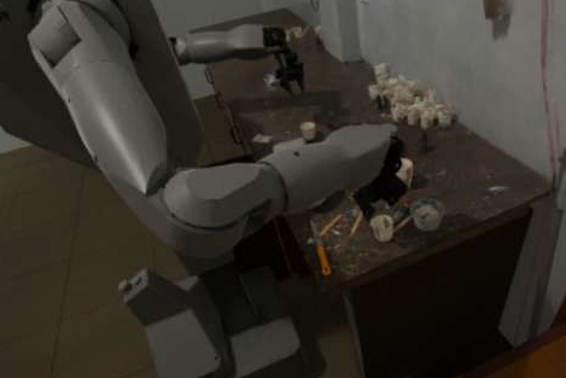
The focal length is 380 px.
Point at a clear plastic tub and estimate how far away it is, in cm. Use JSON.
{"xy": [432, 202], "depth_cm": 106.2}
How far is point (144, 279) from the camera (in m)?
1.284
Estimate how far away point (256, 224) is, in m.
0.598
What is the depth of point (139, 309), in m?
1.310
